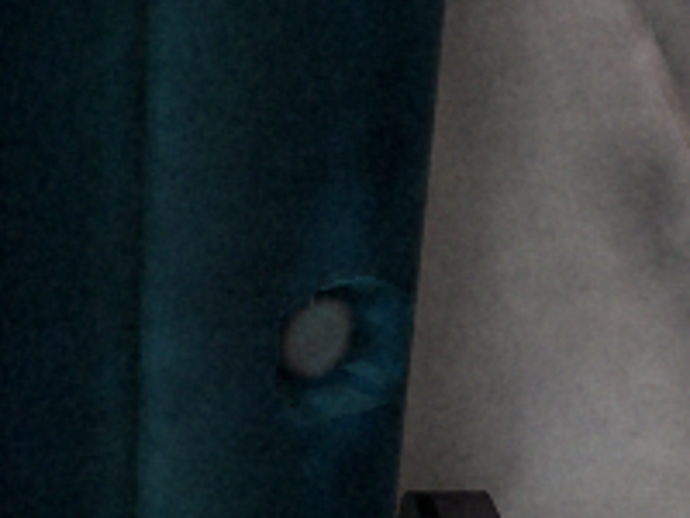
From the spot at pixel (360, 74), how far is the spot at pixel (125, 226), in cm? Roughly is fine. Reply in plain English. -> Best guess: 2 cm.
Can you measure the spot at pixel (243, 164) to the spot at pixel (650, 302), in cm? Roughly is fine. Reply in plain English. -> Best guess: 5 cm.
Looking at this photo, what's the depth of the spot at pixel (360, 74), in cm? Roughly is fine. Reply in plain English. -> The depth is 11 cm.
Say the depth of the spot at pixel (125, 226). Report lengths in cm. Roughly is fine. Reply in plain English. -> I'd say 11 cm.
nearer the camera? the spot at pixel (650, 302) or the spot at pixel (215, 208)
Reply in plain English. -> The spot at pixel (215, 208), it seems.
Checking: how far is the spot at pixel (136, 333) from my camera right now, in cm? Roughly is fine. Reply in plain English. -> Estimated at 12 cm.
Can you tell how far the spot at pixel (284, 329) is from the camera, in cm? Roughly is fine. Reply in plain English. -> That's 12 cm.
